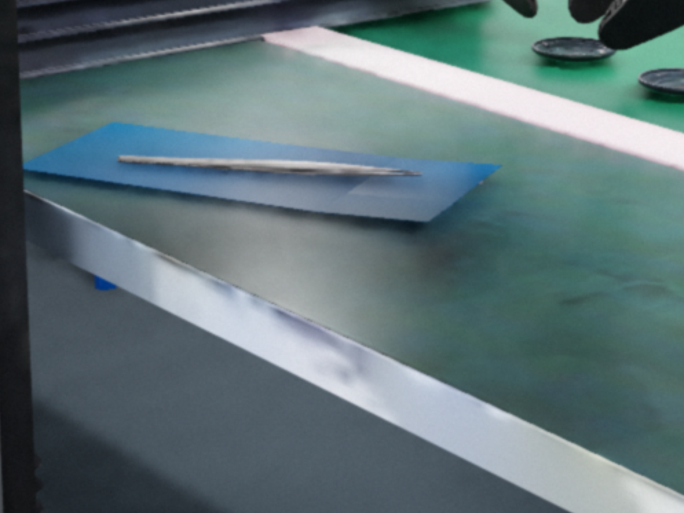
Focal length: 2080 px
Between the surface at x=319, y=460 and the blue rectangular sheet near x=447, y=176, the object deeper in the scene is the surface at x=319, y=460.
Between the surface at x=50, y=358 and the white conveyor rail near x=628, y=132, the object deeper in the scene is the surface at x=50, y=358.
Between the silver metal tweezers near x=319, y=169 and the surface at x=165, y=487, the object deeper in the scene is the surface at x=165, y=487.
